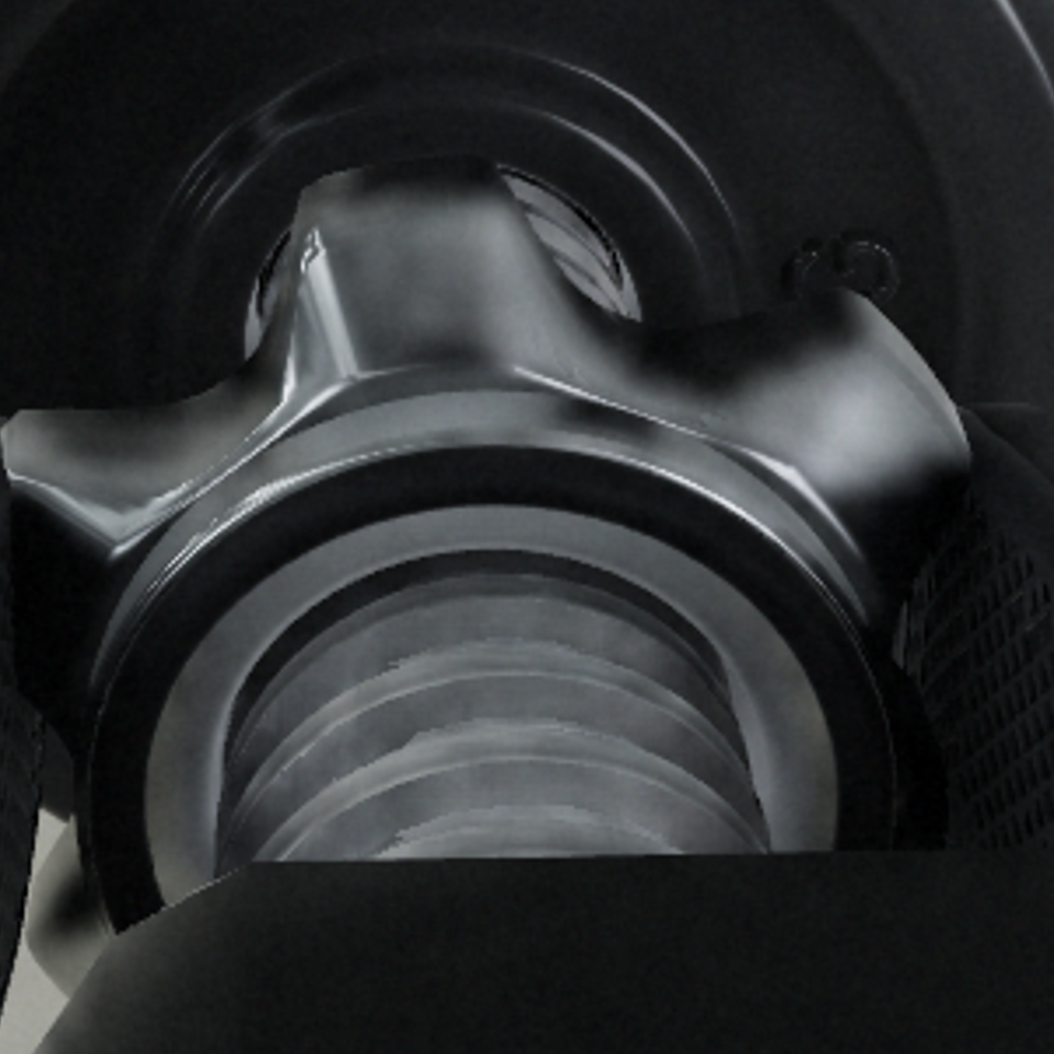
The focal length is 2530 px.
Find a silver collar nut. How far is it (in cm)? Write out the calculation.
Position in the image: (831, 463)
Endpoints: (10, 616), (969, 454)
Apparent size = √((969 − 10)² + (616 − 454)²) = 973 px
Real size ≈ 4.5 cm
Distance = focal length × real size ÷ apparent size = 2530 × 4.5 ÷ 973 = 11.7 cm
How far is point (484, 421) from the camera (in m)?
0.11
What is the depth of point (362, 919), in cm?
3.6
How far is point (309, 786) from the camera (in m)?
0.10
